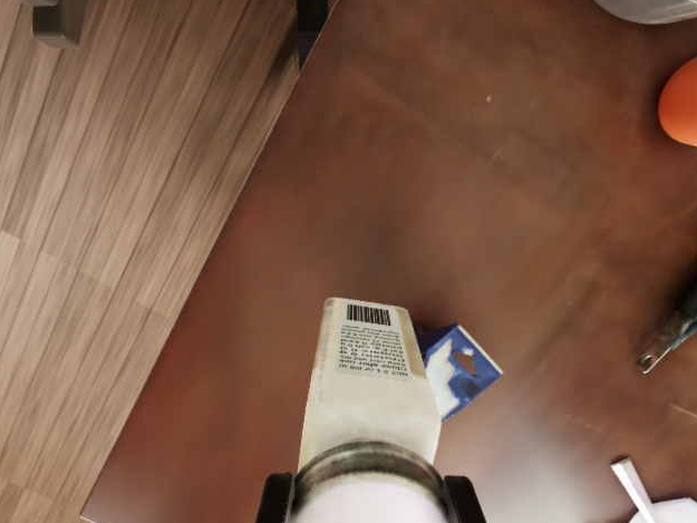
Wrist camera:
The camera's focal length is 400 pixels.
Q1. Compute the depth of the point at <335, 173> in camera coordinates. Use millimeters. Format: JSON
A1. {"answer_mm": 296}

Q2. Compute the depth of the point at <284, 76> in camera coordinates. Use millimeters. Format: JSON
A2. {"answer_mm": 973}

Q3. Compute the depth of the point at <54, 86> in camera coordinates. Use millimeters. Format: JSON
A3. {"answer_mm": 996}

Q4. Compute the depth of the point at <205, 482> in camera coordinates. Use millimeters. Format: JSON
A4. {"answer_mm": 395}

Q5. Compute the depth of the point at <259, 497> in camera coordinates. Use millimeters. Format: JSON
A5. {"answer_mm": 400}

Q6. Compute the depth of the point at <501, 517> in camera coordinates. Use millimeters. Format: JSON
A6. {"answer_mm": 399}

